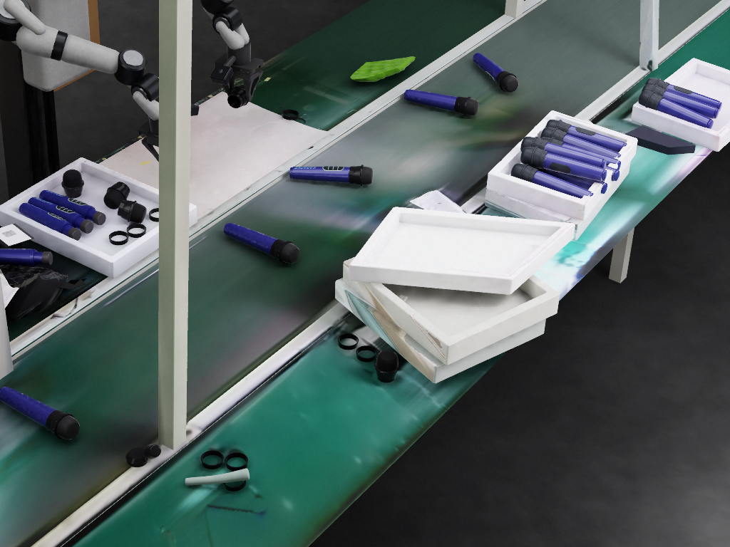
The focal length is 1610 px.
Range to the blue microphone at <361, 174> (m)? Reply in plain English.
From where the picture was taken, the blue microphone at <361, 174> is about 3.85 m away.
camera distance: the point at <697, 289> less than the stacked white tray at <427, 256>? (Y/N)
N
how far the point at <537, 546> from the blue microphone at <361, 174>
In m, please. Reply in plain English.
In the real scene, the point at <537, 546> and the blue microphone at <361, 174> are separated by 1.01 m, point to point.
